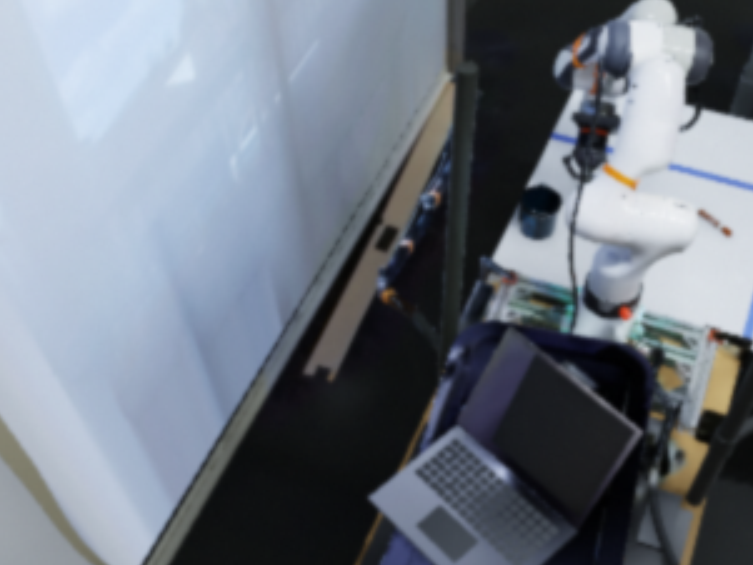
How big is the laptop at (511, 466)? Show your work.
Actual span ≈ 40.8 cm
Opposite edges: (432, 564), (581, 382)
Span in the image = √((581 - 432)² + (564 - 382)²) = 235 px
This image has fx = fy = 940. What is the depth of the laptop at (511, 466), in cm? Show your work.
Distance = focal length · actual span / span in the image = 940 · 40.8 / 235 = 163.2 cm
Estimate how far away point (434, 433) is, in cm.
180.3
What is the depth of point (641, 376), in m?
1.813
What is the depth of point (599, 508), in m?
1.681
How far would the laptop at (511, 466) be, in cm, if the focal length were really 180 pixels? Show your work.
Distance = focal length · actual span / span in the image = 180 · 40.8 / 235 = 31.3 cm
